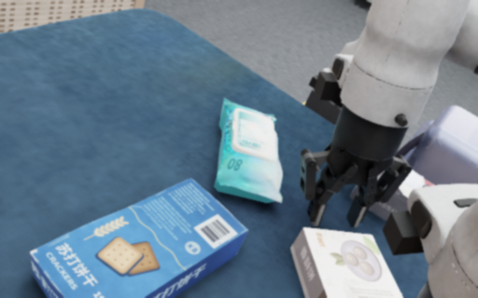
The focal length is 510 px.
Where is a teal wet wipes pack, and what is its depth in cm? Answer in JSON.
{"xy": [253, 161], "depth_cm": 66.9}
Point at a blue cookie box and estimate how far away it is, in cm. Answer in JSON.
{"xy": [118, 255], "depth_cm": 48.4}
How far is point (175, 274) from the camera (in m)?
0.49
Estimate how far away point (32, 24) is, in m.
1.29
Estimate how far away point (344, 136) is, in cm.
55.7
